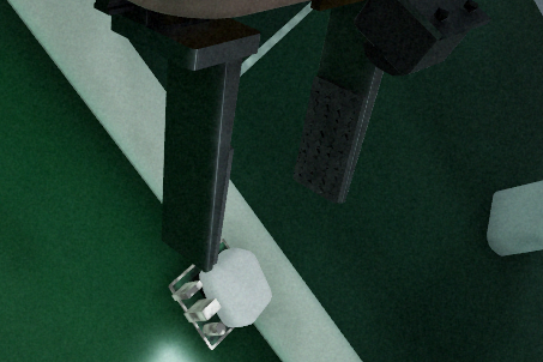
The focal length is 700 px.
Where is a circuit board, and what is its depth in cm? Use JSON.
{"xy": [247, 294], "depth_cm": 32.5}
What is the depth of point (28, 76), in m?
0.310
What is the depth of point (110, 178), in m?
0.324
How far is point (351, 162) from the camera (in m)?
0.290
